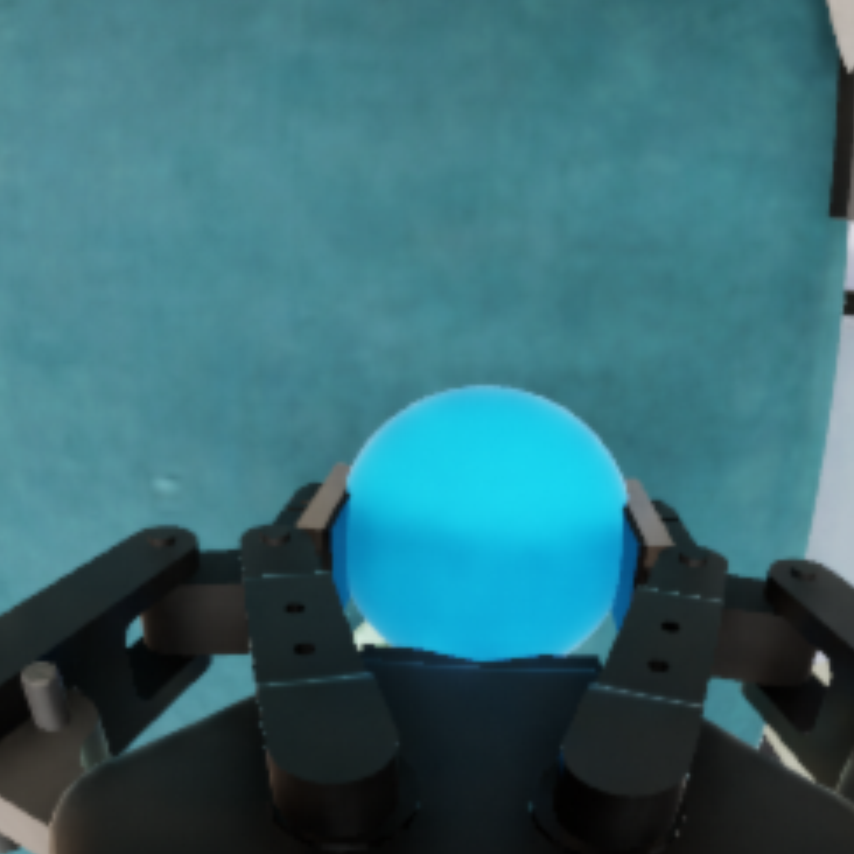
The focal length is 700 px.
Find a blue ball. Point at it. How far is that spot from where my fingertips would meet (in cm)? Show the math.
Where the fingertips would meet: pixel (484, 519), depth ≈ 15.0 cm
Blue ball: pixel (502, 530), depth ≈ 11.5 cm
Forward = object depth − fingertip depth = 11.5 − 15.0 = -3.5 cm
Right of the fingertips ≈ 0.3 cm
Down from the fingertips ≈ -0.8 cm
Straight-line distance = √(forward² + right² + down²) = √((-3.5)² + 0.3² + (-0.8)²) = 3.6 cm
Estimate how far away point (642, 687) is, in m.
0.067
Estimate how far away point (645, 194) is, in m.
0.208
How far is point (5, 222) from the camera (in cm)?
19.2
